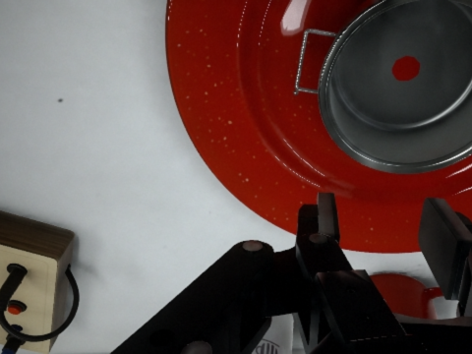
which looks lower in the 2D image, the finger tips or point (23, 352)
Point (23, 352) is lower in the 2D image.
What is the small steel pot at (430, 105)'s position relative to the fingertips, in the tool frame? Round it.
Your fingertips get to the small steel pot if you move the hand 2 in to the right, 1 in up and 4 in forward.
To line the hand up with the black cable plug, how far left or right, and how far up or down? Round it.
To point right at the black cable plug, I need to shift 9 in to the left and 4 in down.
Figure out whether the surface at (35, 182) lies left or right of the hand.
In this image, the surface at (35, 182) sits on the gripper's left.
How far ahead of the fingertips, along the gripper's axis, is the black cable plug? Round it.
The along-axis distance from the fingertips to the black cable plug works out to 4 in.
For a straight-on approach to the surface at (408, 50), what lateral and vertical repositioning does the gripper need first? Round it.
Aligning the claw with the surface at (408, 50) in the gripper's own frame takes 1 in to the right and 2 in up.
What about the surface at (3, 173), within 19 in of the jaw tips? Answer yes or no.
yes
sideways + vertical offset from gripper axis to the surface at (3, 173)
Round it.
In the gripper's frame, pointing the fingers straight at the surface at (3, 173) calls for a shift of 9 in to the left and 1 in down.
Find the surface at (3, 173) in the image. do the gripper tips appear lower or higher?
The gripper tips are lower in the image.
